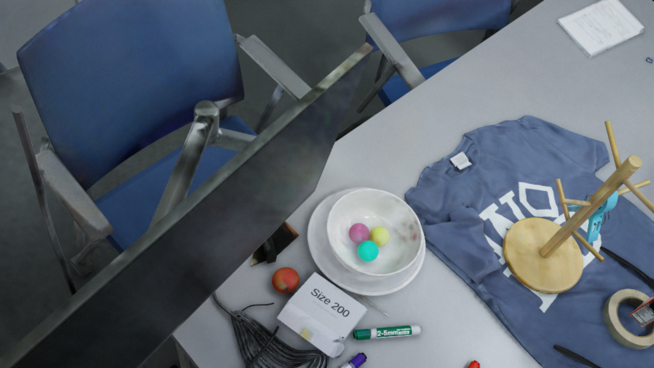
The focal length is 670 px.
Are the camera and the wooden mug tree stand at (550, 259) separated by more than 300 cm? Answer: no
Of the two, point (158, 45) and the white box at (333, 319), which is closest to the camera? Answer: the white box at (333, 319)
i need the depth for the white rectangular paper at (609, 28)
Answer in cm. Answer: about 173 cm
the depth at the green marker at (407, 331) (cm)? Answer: about 120 cm
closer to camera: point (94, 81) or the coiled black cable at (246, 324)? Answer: the coiled black cable at (246, 324)
